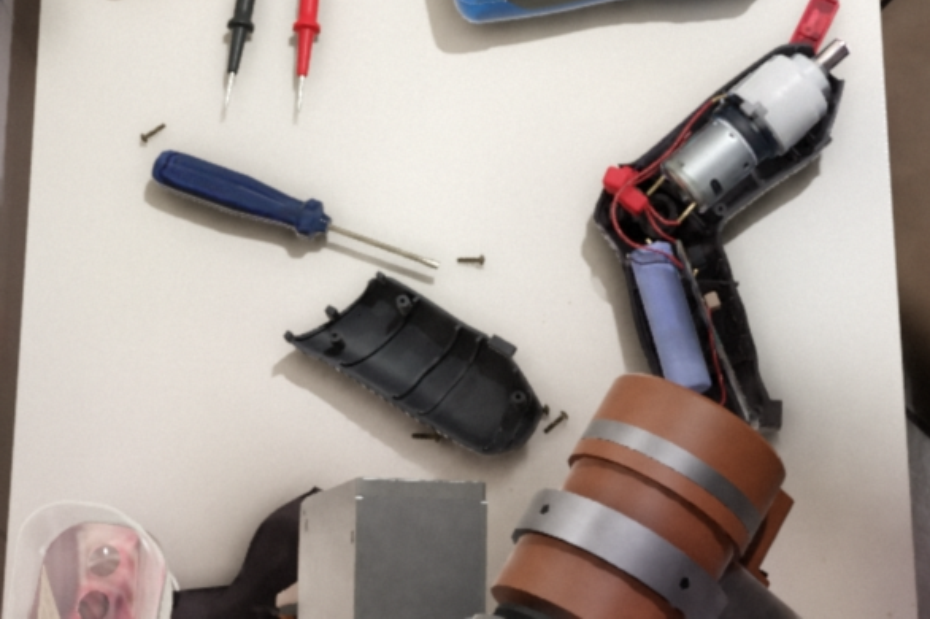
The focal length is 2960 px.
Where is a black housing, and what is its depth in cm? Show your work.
Position in the image: (372, 349)
Endpoints: (329, 304), (537, 423)
Size in pixels = sqrt((537 - 329)**2 + (423 - 304)**2) = 240 px
Physical size ~ 10.5 cm
Depth = focal length * physical size / size in pixels = 2960 * 10.5 / 240 = 129.5 cm
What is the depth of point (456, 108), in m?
1.319
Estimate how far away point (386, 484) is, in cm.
95.1
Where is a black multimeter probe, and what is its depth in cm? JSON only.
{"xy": [246, 5], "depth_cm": 133.1}
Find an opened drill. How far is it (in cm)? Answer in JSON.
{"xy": [689, 308], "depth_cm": 127.5}
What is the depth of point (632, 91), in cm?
131.8
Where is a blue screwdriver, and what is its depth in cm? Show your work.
Position in the image: (205, 176)
Endpoints: (152, 163), (439, 264)
Size in pixels = sqrt((439 - 152)**2 + (264 - 163)**2) = 304 px
Physical size ~ 13.5 cm
Depth = focal length * physical size / size in pixels = 2960 * 13.5 / 304 = 131.4 cm
